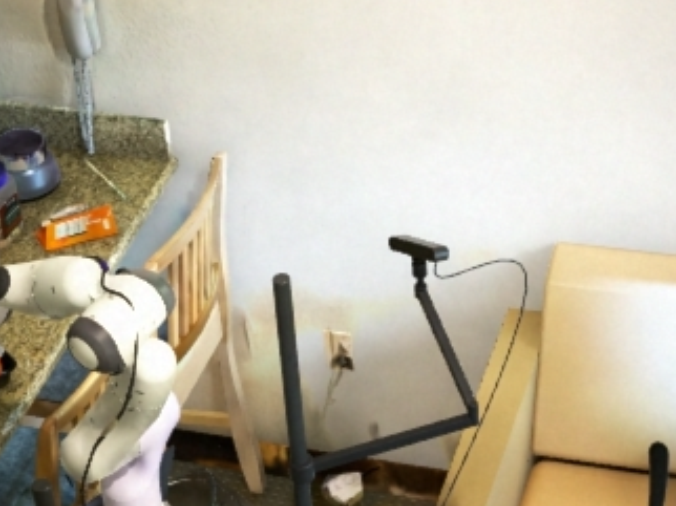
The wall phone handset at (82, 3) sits 4.9 metres from the camera.
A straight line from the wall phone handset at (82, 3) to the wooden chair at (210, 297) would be 0.7 metres long.
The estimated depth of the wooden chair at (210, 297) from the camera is 5.1 metres.
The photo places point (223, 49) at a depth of 4.9 metres.
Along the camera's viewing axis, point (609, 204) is 4.9 metres out.
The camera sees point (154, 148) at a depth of 5.1 metres.
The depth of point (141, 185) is 5.1 metres.
